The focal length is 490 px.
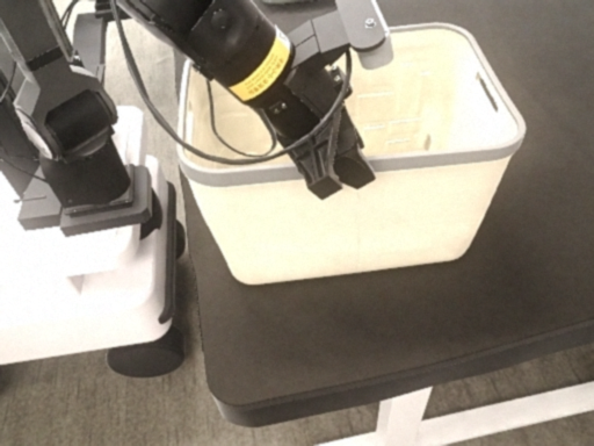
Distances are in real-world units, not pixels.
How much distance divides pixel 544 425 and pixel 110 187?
1.141 metres

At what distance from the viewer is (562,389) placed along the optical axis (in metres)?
1.208

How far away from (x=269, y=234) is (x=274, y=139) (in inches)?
7.22

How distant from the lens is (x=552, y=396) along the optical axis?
1199mm

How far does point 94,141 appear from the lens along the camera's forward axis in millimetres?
610

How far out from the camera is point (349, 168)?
0.422m

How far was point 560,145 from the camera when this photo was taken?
0.746 metres

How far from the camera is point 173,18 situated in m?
0.289

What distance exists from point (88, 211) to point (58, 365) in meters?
0.919

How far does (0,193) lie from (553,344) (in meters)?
1.032

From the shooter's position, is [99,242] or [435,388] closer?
[99,242]

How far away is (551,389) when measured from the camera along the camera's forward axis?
1239 mm

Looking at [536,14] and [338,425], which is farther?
[338,425]

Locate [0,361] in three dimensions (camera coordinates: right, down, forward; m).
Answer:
(-0.679, 0.318, 1.113)

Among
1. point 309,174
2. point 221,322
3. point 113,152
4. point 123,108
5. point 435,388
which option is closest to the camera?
point 309,174

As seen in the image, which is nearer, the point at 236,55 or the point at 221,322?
the point at 236,55

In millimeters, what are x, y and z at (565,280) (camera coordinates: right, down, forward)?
(325, 70, 588)

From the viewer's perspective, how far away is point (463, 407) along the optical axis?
48.29 inches

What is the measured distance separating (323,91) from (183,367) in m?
1.161

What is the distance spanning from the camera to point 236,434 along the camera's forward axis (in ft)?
4.014

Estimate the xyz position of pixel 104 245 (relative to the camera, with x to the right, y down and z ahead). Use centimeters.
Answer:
(-36.0, 4.2, 91.0)

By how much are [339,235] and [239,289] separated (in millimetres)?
157

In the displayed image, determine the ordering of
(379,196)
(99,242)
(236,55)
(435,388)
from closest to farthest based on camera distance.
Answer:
(236,55) < (379,196) < (99,242) < (435,388)
